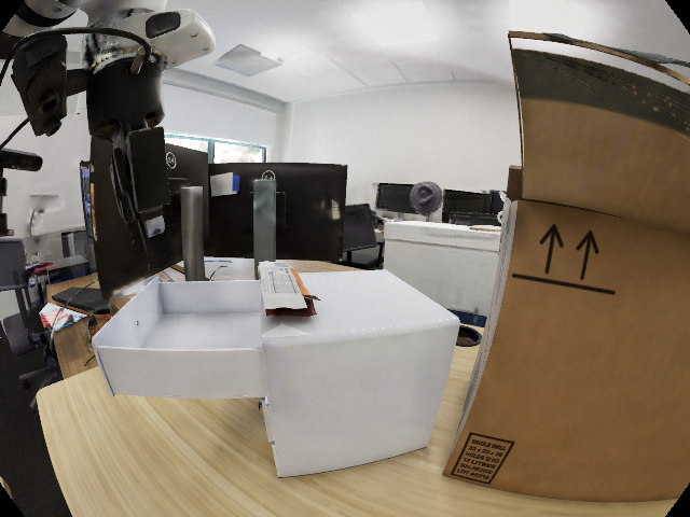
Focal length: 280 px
Can you tell how far the brown cardboard box at (x=537, y=409) is from the camera (millimetres)?
=> 160 millimetres
Estimate the distance from the camera to the surface at (x=56, y=392). [millimetres]
=> 223 millimetres
please estimate depth for the food packet at (x=275, y=277)
[millimetres]
=> 251 millimetres
For this photo, is the surface at (x=480, y=236) or the white drawer cabinet at (x=364, y=366) closer to the camera?
=> The white drawer cabinet at (x=364, y=366)
Estimate the camera's range to the surface at (x=401, y=257). [millimetres]
=> 890 millimetres
